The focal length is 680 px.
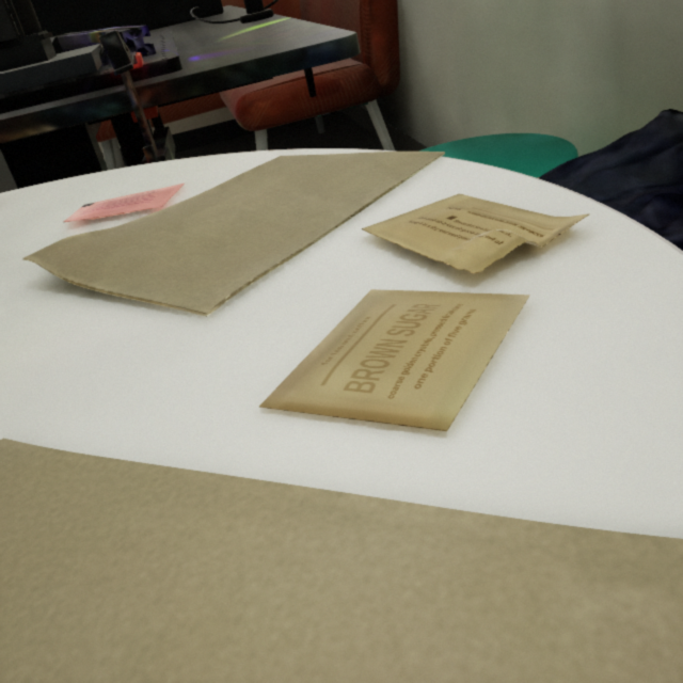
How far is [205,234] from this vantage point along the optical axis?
0.951 ft

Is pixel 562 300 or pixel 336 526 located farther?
pixel 562 300

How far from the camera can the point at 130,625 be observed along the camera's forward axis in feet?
0.383

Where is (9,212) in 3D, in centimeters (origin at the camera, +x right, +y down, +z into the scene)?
(-20.3, -7.8, 41.7)

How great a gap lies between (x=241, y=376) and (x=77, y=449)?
0.046 m

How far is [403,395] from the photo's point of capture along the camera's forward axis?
6.29 inches

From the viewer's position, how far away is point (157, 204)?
0.356m

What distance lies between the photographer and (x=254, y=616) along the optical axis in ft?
0.373

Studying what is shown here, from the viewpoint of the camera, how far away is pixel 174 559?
129mm

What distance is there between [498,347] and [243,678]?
0.335 feet

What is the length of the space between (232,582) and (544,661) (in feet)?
0.177

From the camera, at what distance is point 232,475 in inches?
5.94

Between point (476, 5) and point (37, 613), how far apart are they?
2.020 meters

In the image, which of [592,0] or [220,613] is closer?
[220,613]

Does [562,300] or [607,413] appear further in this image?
[562,300]

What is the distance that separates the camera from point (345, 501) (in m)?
0.133

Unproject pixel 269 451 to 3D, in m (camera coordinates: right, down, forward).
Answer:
(-0.016, 0.025, 0.156)

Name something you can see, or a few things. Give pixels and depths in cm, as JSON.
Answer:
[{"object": "pink rectangular packet", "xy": [152, 202], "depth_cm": 36.0}, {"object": "small tan sugar sachet", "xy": [406, 379], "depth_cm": 16.4}, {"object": "brown paper", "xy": [205, 236], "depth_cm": 28.8}]
